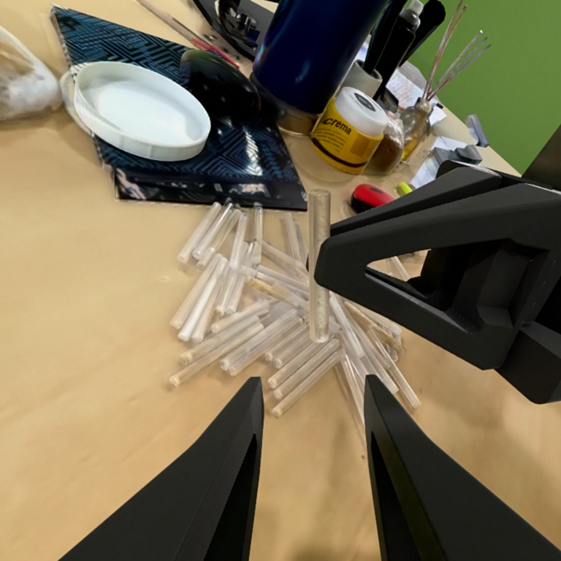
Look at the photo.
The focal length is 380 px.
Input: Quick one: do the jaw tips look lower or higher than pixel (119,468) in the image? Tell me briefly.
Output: In the image, the jaw tips appear higher than pixel (119,468).
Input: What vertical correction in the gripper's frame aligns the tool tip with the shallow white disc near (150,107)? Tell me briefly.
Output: You'd move 49 millimeters up.
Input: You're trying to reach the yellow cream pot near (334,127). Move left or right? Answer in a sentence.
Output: The lateral correction needed for the yellow cream pot near (334,127) is to the right.
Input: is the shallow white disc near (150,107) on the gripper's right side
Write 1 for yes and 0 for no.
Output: 0
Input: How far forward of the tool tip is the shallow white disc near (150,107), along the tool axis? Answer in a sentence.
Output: Measured along the approach axis, the fingertips are short of the shallow white disc near (150,107) by 281 millimeters.
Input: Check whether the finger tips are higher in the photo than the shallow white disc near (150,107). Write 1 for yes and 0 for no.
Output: 0.
